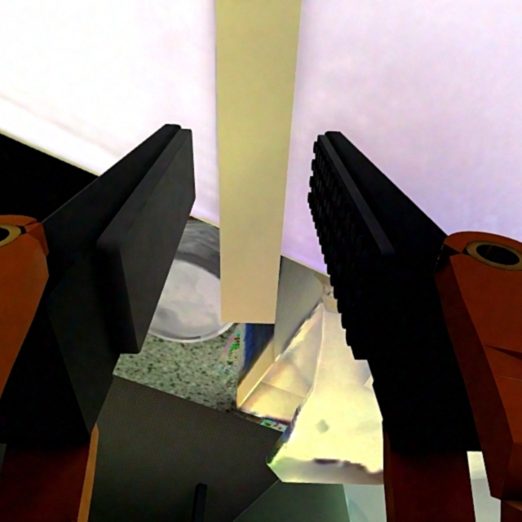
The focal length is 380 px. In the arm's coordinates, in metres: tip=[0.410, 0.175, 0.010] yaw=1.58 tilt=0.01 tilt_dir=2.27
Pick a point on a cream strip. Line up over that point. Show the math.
Cream strip: pixel (250, 218)
Going straight down, the gripper lands at: (252, 142)
Offset right in the image ≈ 0.001 m
Offset up in the image ≈ -0.029 m
Image right, in the arm's axes = (cos(yaw), sin(yaw)) = (cos(1.58), sin(1.58)) = (-0.009, 1.000)
Image up, in the arm's axes = (-sin(yaw), cos(yaw)) = (-1.000, -0.009)
Move = offset right × image right + offset up × image up = 0.001 × (-0.009, 1.000) + (-0.029) × (-1.000, -0.009) = (0.029, 0.001) m
Goal = tip + move = (0.410, 0.175) + (0.029, 0.001) = (0.439, 0.176) m
Distance to move = √(0.029² + 0.001²) = 0.029 m
Lined up before moving (within 0.02 m)? 0.029 ≥ 0.02, so no
